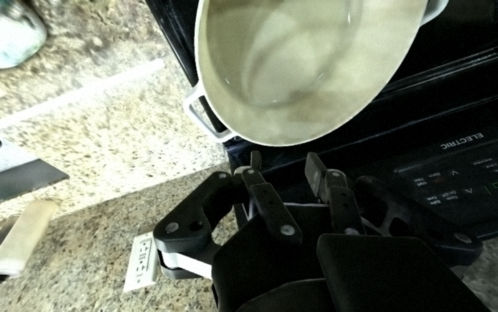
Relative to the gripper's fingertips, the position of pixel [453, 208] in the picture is lower.
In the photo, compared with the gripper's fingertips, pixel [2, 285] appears lower.
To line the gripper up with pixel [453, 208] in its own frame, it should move 251 millimeters to the right and 97 millimeters down.
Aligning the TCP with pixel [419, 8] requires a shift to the right.
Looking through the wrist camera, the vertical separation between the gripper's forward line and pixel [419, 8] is 134 millimeters up.
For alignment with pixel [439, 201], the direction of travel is right.
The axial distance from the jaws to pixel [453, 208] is 57 millimeters.
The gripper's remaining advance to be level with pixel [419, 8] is 88 millimeters.
